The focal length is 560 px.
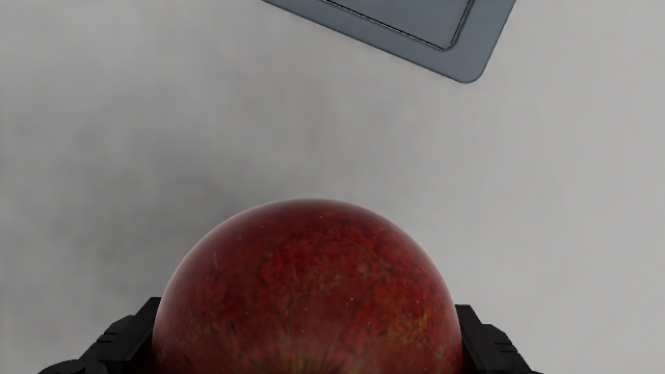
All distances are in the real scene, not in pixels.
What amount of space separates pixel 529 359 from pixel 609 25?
0.474ft

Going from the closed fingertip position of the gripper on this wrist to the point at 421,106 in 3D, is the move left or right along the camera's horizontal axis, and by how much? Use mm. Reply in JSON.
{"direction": "right", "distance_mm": 40}

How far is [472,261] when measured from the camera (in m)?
0.234

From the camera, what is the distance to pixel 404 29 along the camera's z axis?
0.687 feet

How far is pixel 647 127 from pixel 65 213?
23.5 cm

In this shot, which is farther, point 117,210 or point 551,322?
point 551,322

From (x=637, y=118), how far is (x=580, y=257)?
0.200ft

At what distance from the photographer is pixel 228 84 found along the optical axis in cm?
21.1

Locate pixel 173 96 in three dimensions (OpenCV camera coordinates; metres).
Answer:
(-0.061, -0.035, 0.211)

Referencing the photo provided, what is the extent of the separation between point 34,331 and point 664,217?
269 mm

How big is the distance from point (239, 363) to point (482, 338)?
0.055 metres

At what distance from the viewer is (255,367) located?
3.82 inches

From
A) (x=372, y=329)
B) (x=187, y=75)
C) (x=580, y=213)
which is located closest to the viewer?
(x=372, y=329)

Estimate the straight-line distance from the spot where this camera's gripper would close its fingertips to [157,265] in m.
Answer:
0.106

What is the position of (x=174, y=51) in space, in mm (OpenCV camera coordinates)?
(-59, -50, 207)

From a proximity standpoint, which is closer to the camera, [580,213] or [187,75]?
[187,75]

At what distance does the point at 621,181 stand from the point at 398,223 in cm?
9.3

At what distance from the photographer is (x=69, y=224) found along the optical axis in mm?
223

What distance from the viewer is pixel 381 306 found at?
0.101 meters

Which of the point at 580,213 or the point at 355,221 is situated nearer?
the point at 355,221

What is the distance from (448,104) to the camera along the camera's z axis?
0.711 ft

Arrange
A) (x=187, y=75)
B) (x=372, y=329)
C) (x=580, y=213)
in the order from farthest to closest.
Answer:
1. (x=580, y=213)
2. (x=187, y=75)
3. (x=372, y=329)

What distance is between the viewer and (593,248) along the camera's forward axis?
0.235 metres

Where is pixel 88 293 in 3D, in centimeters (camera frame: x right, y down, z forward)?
(-10.1, 4.4, 23.1)

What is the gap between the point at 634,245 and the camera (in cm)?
23.6

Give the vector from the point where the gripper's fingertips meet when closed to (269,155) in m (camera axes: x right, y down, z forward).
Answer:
(-0.019, -0.052, 0.072)

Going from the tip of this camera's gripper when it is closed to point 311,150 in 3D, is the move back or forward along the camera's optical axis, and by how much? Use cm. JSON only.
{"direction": "forward", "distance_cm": 7.2}
